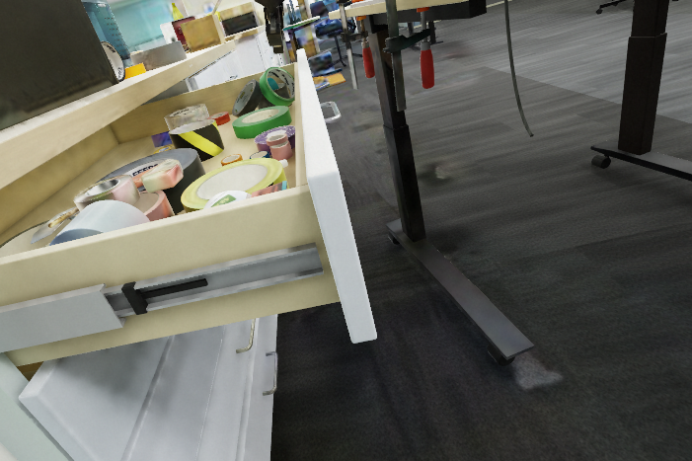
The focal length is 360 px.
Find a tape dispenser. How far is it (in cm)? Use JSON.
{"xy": [109, 192], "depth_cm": 38.0}
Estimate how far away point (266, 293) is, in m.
0.283
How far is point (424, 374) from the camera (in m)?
0.939
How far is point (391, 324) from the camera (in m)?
1.106
